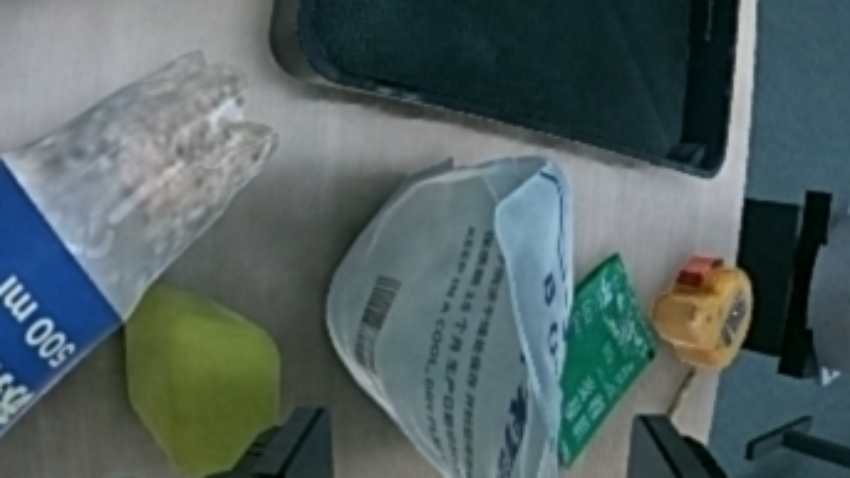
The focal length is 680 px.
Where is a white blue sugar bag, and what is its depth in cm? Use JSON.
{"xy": [432, 328], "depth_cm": 20.9}
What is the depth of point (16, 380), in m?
0.150
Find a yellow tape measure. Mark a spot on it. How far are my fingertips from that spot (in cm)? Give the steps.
Where the fingertips would meet: pixel (480, 451), depth ≈ 15.2 cm
Yellow tape measure: pixel (695, 330), depth ≈ 39.8 cm
Forward = object depth − fingertip depth = 39.8 − 15.2 = 24.6 cm
Right of the fingertips ≈ 13.1 cm
Down from the fingertips ≈ -2.7 cm
Distance = √(forward² + right² + down²) = √(24.6² + 13.1² + (-2.7)²) = 28.0 cm
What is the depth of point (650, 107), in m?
0.376
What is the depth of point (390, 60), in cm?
26.1
